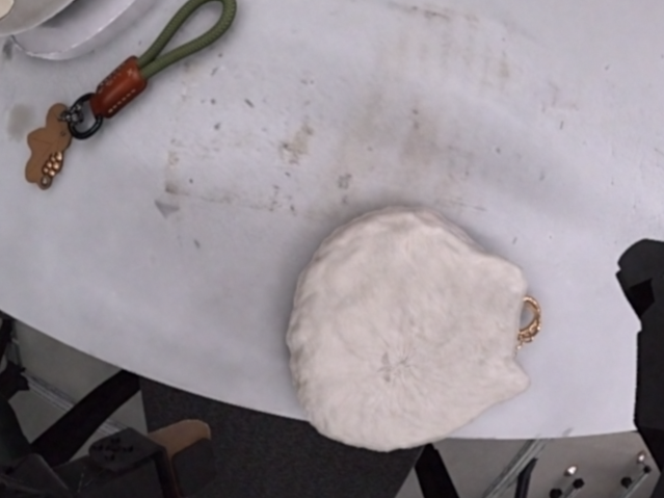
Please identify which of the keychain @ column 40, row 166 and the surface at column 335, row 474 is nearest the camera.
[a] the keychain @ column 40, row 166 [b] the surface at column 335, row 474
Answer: [a] the keychain @ column 40, row 166
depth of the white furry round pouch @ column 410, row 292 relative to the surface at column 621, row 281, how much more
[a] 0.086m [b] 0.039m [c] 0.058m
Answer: [a] 0.086m
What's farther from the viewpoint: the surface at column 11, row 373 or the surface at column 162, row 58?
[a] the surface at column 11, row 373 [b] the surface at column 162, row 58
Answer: [a] the surface at column 11, row 373
